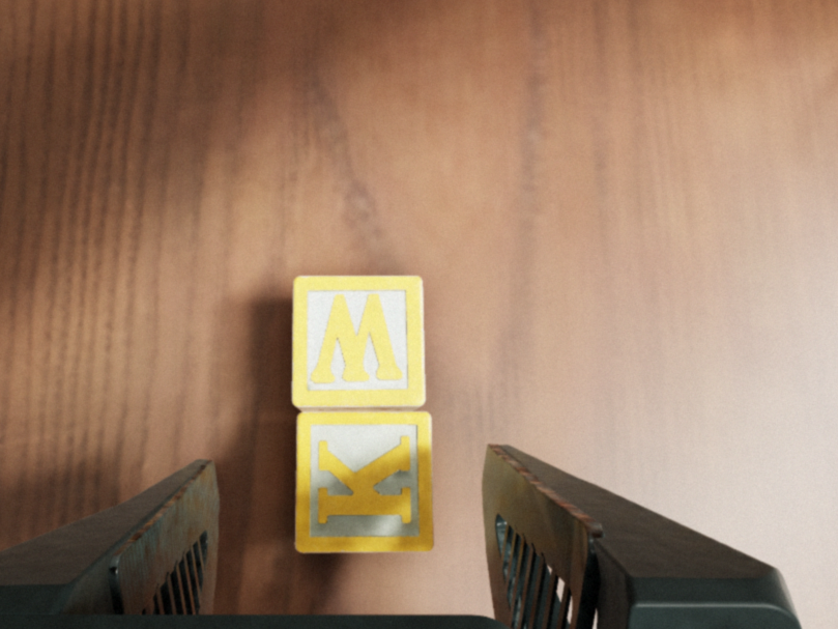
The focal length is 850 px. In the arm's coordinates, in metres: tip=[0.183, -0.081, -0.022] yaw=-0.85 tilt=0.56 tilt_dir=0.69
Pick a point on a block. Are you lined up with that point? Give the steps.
Block: pixel (358, 482)
Where the gripper would land: (352, 483)
Gap right in the picture ≈ 0.001 m
Gap up in the picture ≈ 0.001 m
Picture right, in the arm's axes = (cos(yaw), sin(yaw)) = (cos(-0.85), sin(-0.85)) = (0.660, -0.751)
Picture up, in the arm's axes = (-sin(yaw), cos(yaw)) = (0.751, 0.660)
Move = gap right * picture right + gap up * picture up = 0.001 * (0.660, -0.751) + 0.001 * (0.751, 0.660) = (0.001, 0.000) m
Goal = tip + move = (0.183, -0.081) + (0.001, 0.000) = (0.184, -0.081) m
Length of the move = sqrt(0.001^2 + 0.000^2) = 0.001 m
Lined up (within 0.02 m)? 0.001 < 0.02, so yes
